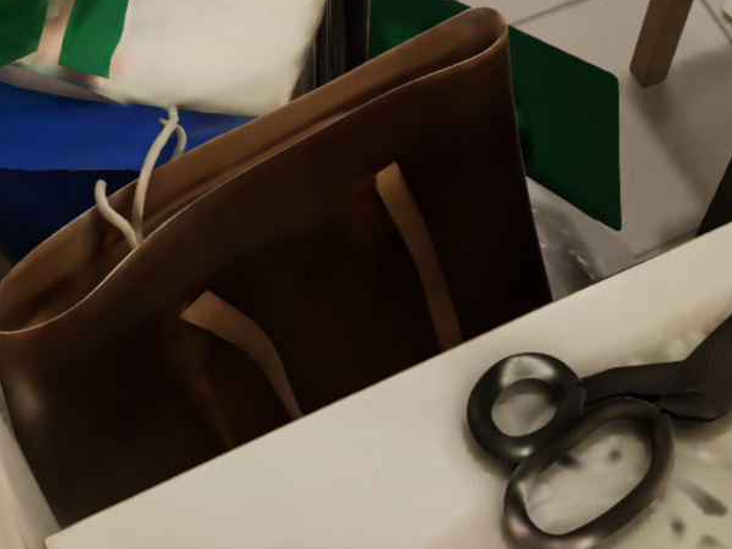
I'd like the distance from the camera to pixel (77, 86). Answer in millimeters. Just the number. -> 754
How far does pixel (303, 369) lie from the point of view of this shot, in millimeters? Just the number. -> 708
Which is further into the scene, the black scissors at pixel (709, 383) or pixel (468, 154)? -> pixel (468, 154)
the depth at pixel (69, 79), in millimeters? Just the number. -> 753
